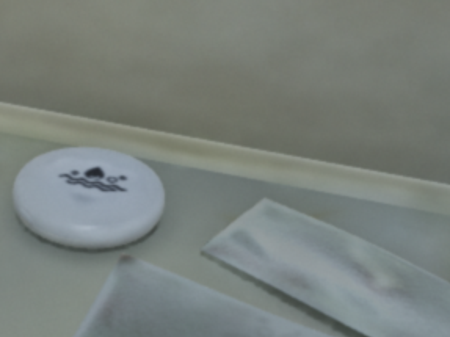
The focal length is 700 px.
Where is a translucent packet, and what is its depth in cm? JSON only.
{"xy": [298, 246], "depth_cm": 18.9}
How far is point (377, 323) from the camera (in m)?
0.166
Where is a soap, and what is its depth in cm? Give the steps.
Position in the image: (57, 184)
Endpoints: (12, 198), (164, 198)
Span in the image = 164 - 12 = 152 px
Physical span ~ 4.2 cm
Depth = focal length * physical span / span in the image = 700 * 4.2 / 152 = 19.3 cm
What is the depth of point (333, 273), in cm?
17.9
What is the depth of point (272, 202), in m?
0.212
